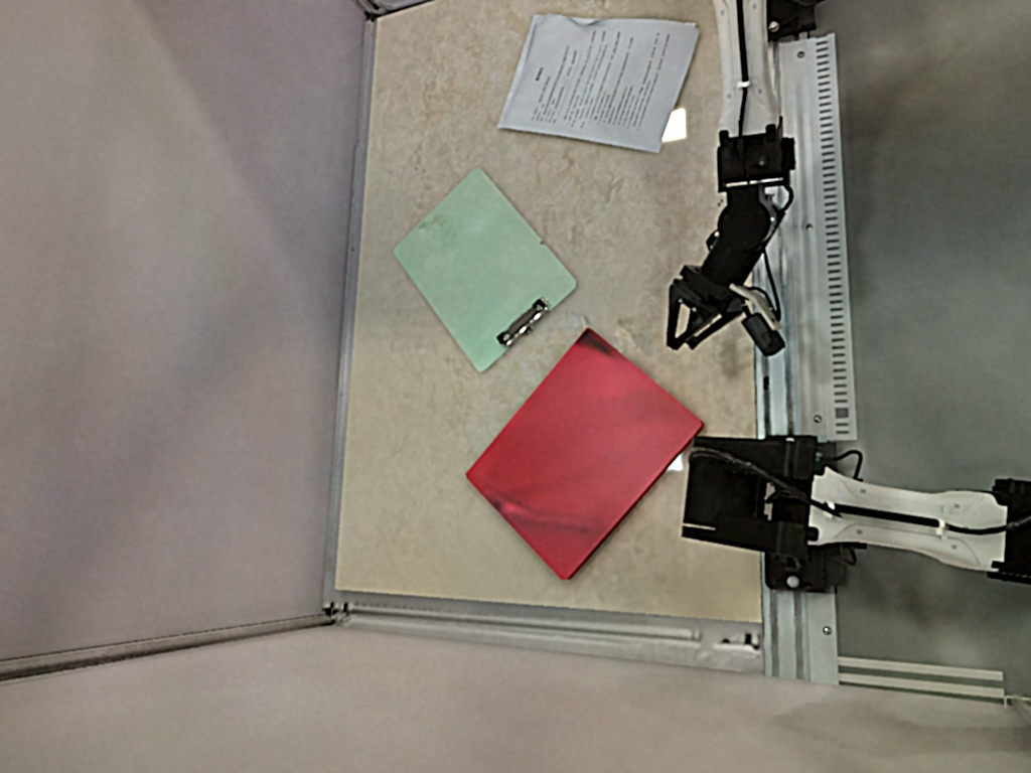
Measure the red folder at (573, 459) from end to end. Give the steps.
Physical span ≈ 31.0 cm
Endpoints: (514, 529), (647, 375)
Span in the image = √((647 − 514)² + (529 − 375)²) = 203 px
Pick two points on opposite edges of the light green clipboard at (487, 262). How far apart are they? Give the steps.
Physical span ≈ 21.9 cm
Endpoints: (434, 309), (530, 227)
Span in the image = √((530 − 434)² + (309 − 227)²) = 126 px
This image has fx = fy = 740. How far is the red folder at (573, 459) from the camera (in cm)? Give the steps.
Distance from the camera = focal length × physical span ÷ span in the image = 740 × 31.0 ÷ 203 = 113.0 cm
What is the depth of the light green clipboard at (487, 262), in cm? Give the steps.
Distance from the camera = focal length × physical span ÷ span in the image = 740 × 21.9 ÷ 126 = 128.6 cm
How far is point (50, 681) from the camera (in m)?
0.81
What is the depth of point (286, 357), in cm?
125.0
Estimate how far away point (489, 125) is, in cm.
131.8
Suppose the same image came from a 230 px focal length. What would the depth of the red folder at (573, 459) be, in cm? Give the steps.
Distance from the camera = focal length × physical span ÷ span in the image = 230 × 31.0 ÷ 203 = 35.1 cm
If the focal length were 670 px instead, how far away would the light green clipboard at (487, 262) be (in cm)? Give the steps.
Distance from the camera = focal length × physical span ÷ span in the image = 670 × 21.9 ÷ 126 = 116.5 cm
